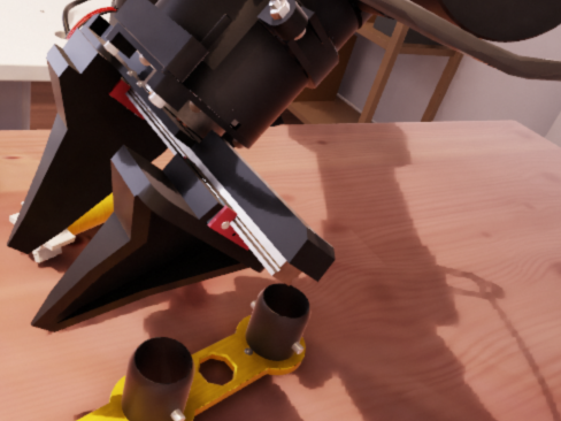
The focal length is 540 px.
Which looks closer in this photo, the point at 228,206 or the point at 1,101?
the point at 228,206

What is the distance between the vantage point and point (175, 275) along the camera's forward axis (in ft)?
0.63

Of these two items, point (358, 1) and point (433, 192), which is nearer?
point (358, 1)

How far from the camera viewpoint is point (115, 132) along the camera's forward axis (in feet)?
0.73

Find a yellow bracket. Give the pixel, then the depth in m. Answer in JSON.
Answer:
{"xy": [167, 390], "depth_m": 0.213}

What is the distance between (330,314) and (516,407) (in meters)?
0.11

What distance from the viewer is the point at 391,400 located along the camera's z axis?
0.936ft

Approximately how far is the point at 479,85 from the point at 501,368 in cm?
180.2

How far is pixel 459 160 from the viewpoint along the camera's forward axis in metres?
0.57

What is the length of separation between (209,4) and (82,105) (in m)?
0.07

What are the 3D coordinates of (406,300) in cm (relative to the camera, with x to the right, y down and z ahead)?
(7.9, 5.7, 35.7)

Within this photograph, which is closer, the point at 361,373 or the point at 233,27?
the point at 233,27

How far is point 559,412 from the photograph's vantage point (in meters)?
0.31

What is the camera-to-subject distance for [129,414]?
0.22m

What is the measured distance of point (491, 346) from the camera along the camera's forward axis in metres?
0.34

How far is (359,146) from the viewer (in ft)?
1.76

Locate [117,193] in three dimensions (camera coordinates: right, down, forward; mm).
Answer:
(-50, -5, 162)

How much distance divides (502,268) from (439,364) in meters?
0.14
